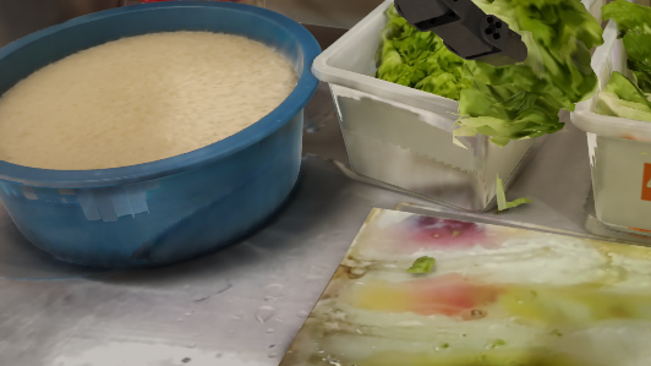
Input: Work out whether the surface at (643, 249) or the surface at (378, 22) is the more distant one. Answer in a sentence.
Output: Given the surface at (643, 249) and the surface at (378, 22), the farther one from the lens is the surface at (378, 22).
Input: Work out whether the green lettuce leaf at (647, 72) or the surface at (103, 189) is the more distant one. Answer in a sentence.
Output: Given the green lettuce leaf at (647, 72) and the surface at (103, 189), the farther one from the lens is the green lettuce leaf at (647, 72).
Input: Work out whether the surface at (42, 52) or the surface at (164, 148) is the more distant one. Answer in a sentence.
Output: Given the surface at (42, 52) and the surface at (164, 148), the farther one from the lens is the surface at (42, 52).
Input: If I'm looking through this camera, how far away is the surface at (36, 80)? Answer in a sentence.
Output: The range from the camera to the surface at (36, 80) is 933 mm.
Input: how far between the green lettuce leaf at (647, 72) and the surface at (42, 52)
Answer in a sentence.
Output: The distance of the green lettuce leaf at (647, 72) from the surface at (42, 52) is about 577 mm.
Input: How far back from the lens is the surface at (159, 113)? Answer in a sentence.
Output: The distance between the camera and the surface at (159, 113) comes out to 856 mm.
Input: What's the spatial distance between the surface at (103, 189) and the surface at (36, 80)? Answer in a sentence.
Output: The vector from the surface at (103, 189) to the surface at (36, 80) has a length of 238 mm.
